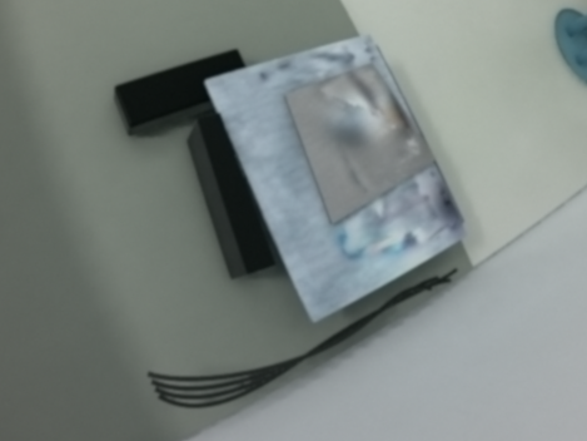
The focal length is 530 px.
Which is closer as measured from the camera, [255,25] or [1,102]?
[1,102]

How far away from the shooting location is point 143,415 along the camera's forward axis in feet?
1.819

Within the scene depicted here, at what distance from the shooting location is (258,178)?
574 mm

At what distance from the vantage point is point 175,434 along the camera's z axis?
0.562 meters

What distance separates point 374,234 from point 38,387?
42.1cm

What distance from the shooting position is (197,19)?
66.3 cm

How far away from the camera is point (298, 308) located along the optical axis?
0.639m

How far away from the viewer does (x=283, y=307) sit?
2.078 feet

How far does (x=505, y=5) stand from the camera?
2.951ft

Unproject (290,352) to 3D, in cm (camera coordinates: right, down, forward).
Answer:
(-0.3, 15.9, 62.6)

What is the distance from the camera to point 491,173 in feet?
2.627

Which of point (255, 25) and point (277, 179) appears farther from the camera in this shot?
point (255, 25)

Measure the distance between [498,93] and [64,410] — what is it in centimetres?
80.5

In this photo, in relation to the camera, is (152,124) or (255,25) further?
(255,25)

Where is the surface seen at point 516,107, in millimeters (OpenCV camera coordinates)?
(390, -191, 851)

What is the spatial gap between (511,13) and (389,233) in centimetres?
58.4

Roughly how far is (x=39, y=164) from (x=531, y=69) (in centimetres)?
83.4

